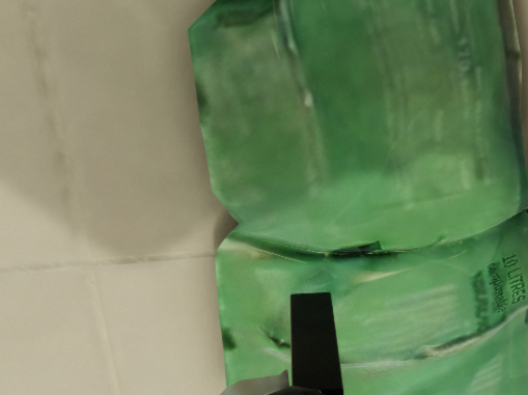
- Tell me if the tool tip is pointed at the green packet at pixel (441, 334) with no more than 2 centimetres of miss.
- No
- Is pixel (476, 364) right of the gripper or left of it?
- Right
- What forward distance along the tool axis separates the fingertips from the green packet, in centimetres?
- 8.2 centimetres
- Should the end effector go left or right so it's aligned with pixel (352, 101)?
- Left
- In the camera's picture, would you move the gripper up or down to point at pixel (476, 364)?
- Down
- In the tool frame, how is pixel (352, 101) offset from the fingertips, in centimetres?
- 1.7 centimetres to the left, 3.2 centimetres up and 5.9 centimetres forward
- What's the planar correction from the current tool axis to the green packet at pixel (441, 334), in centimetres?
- 1.2 centimetres to the right and 4.2 centimetres down
